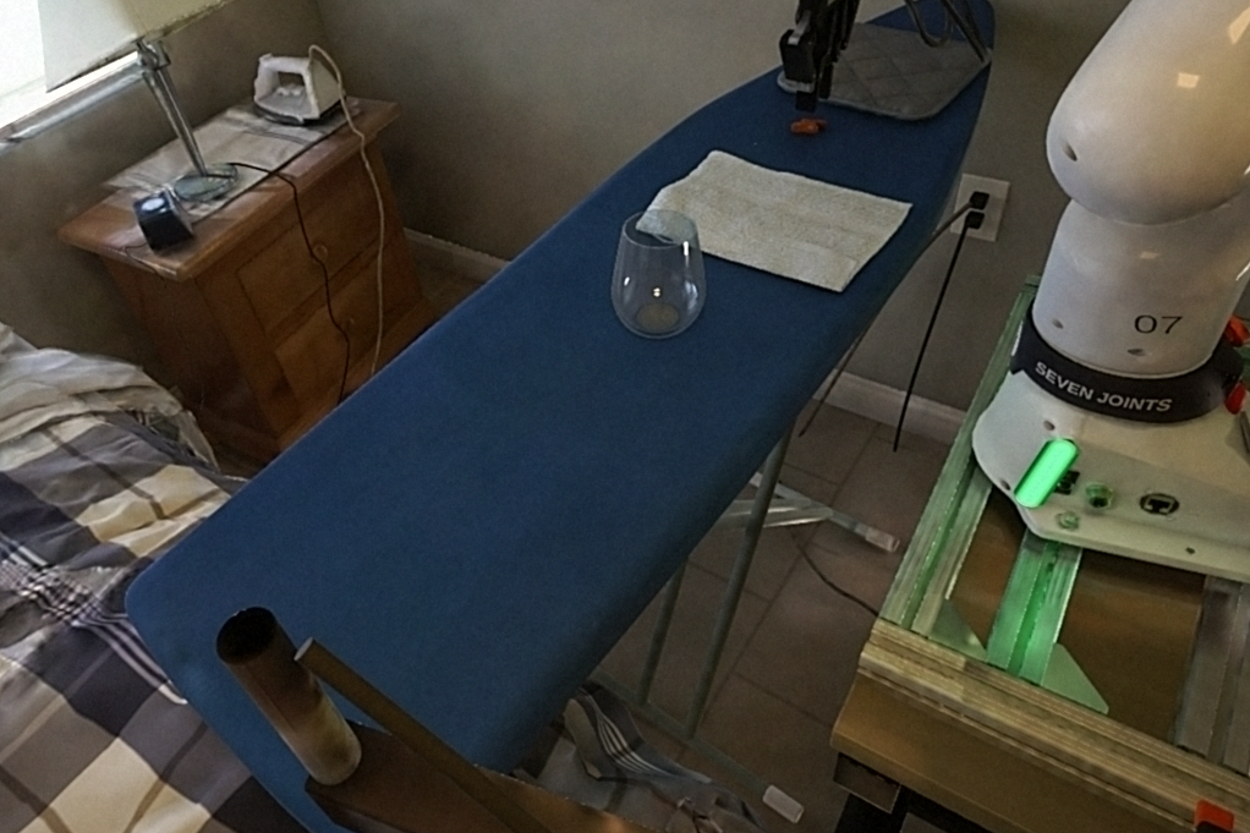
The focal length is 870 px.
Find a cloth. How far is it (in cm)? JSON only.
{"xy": [822, 246], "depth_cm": 89.9}
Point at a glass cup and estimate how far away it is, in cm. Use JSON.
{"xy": [650, 273], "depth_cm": 78.4}
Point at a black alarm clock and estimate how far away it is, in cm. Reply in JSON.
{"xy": [170, 228], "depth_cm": 155.8}
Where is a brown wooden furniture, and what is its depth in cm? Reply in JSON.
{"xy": [308, 356], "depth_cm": 192.6}
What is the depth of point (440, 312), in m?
2.402
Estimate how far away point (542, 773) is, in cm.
75.3
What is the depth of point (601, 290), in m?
0.905
